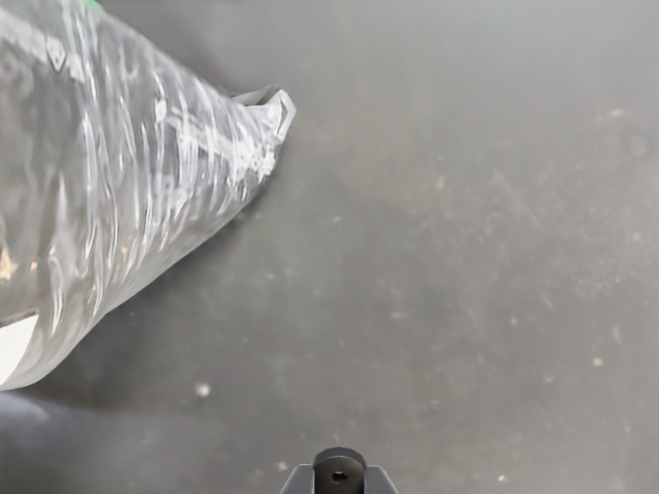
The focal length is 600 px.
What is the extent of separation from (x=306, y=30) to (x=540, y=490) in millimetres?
306

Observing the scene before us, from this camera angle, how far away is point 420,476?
0.364 metres

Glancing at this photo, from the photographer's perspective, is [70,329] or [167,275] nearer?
[70,329]

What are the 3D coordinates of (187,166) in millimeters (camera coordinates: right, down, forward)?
(-70, -40, 297)

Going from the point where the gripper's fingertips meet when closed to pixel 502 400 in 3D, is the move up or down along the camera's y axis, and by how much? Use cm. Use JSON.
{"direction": "down", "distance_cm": 4.8}

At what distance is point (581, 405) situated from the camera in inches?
14.13

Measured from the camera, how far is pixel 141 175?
0.884 feet

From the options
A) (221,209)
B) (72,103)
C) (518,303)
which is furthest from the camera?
(518,303)

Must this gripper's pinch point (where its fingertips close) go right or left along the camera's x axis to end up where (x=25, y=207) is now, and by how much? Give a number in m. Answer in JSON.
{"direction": "left", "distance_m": 0.103}

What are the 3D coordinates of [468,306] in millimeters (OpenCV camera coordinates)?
(82, 35, 354)

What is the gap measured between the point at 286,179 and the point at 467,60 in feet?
0.406

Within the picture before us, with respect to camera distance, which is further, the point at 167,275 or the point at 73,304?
the point at 167,275

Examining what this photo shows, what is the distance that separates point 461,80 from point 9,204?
0.246 m

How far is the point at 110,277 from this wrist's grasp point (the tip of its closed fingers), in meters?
0.182

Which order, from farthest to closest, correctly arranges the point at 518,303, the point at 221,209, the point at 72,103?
the point at 518,303 > the point at 221,209 > the point at 72,103

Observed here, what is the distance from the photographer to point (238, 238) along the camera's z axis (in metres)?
0.352

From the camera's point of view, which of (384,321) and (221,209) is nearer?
(221,209)

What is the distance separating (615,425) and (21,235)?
13.24 inches

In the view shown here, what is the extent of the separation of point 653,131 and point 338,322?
0.212 meters

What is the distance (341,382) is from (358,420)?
26 millimetres

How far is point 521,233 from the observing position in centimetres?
35.0

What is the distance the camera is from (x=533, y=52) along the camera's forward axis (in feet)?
1.119

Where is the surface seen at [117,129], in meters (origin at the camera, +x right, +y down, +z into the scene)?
(-0.090, -0.050, 0.255)

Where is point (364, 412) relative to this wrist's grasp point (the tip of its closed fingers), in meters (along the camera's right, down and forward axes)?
(0.019, 0.056, 0.254)

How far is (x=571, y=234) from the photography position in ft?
1.148

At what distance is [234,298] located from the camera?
0.355m

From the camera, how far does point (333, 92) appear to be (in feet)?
1.129
